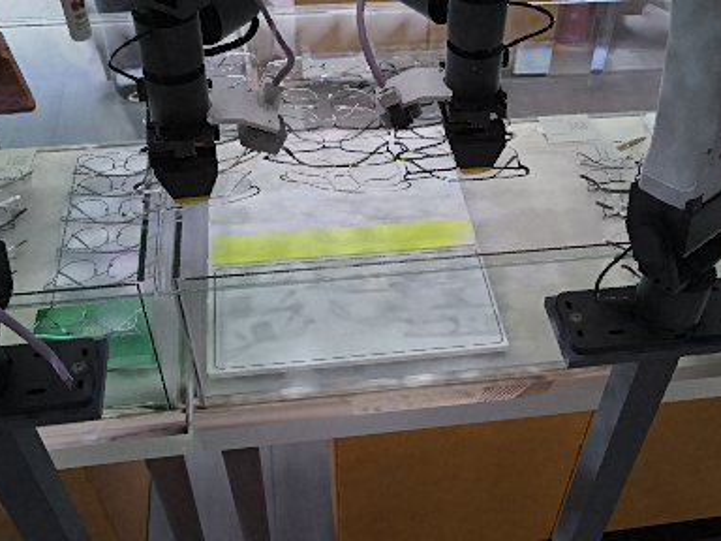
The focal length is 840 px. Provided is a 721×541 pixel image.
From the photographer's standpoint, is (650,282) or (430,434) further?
(430,434)

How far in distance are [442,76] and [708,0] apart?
0.337 m

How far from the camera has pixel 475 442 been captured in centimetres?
127.5

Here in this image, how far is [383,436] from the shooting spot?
4.038ft

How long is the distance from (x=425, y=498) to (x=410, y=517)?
6.2 centimetres

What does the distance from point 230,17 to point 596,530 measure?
0.756 m

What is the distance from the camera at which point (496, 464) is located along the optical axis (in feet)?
4.367

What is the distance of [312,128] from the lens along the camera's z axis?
3.259ft

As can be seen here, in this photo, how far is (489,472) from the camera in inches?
52.95

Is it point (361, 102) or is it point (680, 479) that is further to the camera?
point (680, 479)

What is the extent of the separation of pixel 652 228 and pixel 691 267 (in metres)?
0.066

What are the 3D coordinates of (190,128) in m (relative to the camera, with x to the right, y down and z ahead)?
(-0.161, -0.134, 0.808)

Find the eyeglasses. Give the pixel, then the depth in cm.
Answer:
[380,171], 92.2 cm

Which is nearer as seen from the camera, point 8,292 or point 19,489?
point 8,292

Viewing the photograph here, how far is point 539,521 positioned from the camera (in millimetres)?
1493

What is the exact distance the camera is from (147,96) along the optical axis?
2.607 feet

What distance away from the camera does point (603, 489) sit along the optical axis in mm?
982

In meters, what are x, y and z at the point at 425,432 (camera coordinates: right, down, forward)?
(0.096, 0.240, 1.238)
